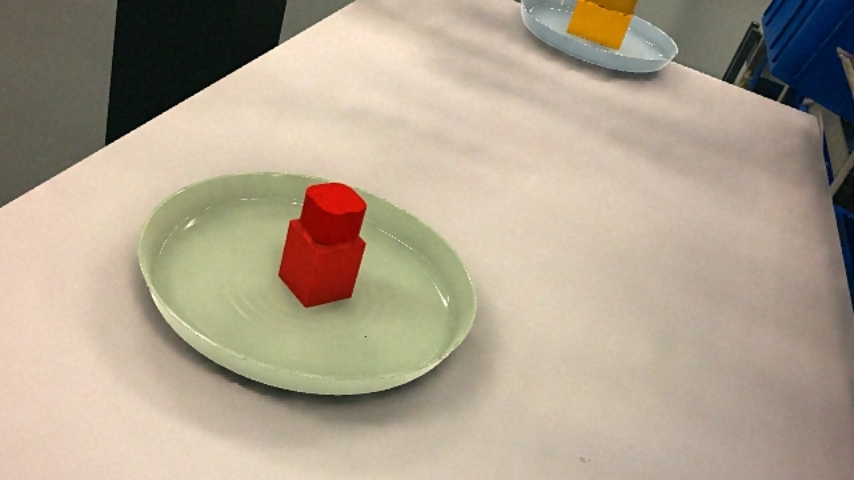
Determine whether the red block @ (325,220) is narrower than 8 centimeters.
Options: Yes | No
Yes
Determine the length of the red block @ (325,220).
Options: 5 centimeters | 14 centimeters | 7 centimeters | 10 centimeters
7 centimeters
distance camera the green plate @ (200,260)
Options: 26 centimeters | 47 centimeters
47 centimeters
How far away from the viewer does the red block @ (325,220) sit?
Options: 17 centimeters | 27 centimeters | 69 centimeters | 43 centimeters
43 centimeters
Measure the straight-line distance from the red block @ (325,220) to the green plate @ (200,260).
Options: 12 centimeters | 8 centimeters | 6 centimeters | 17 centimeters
8 centimeters
